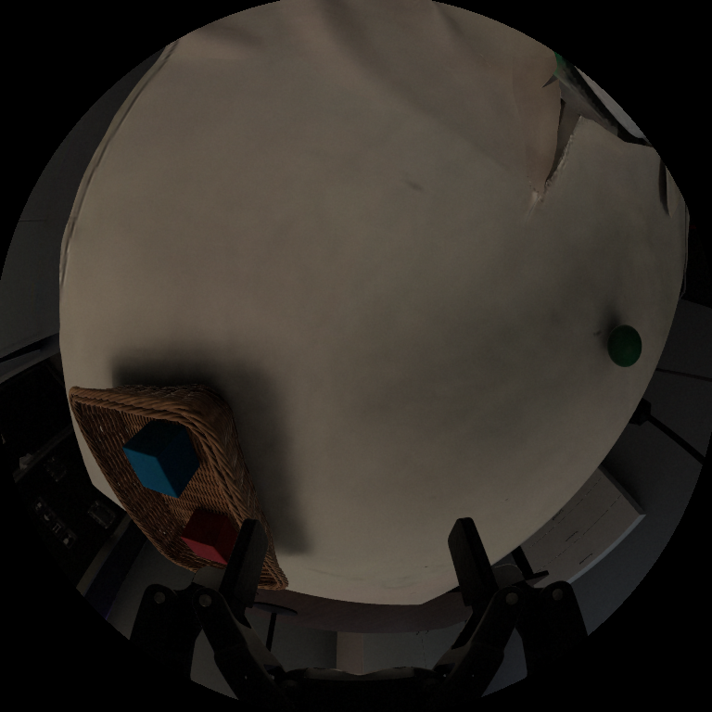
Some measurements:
What's the range from the camera to the green ball at pixel [624, 349]? A rough figure will do.
about 14 cm
distance from camera to the blue cube at pixel [146, 451]? A rough figure will do.
about 14 cm
How far back from the lens is the red cube at pixel [203, 540]? A rough figure will do.
about 19 cm
From the viewpoint of this shot, is pixel [548, 256] under 10 cm away? (yes/no)
no
What's the range from the camera to pixel [238, 407]? A rough figure will do.
about 19 cm
How far into the scene is pixel [200, 495], counting from the camera? A rough figure will do.
about 23 cm
Out of pixel [147, 399] and pixel [451, 200], which is closer in?
pixel [147, 399]
I want to know how far pixel [385, 131] is from the camera. A rough figure will do.
about 12 cm
